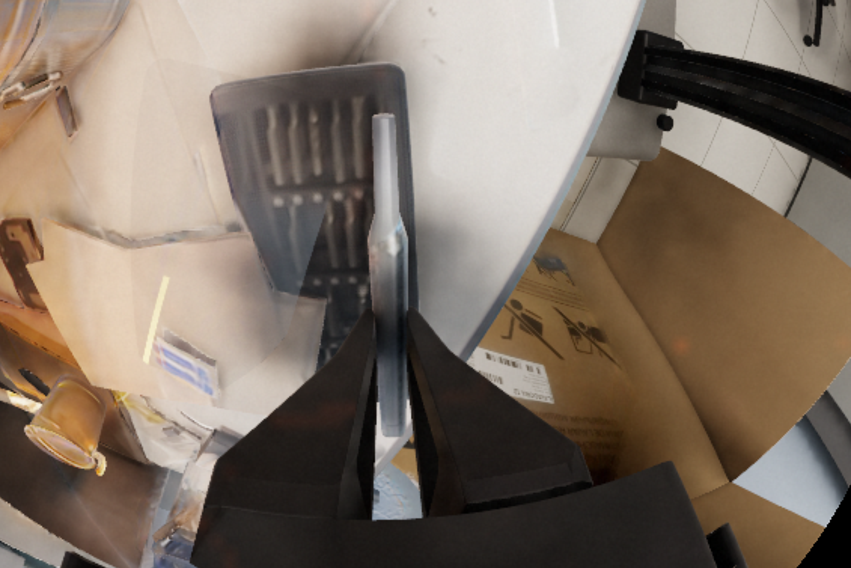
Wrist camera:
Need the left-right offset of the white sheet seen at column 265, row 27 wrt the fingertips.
left 42 millimetres
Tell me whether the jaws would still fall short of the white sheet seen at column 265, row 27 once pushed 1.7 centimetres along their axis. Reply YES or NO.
YES
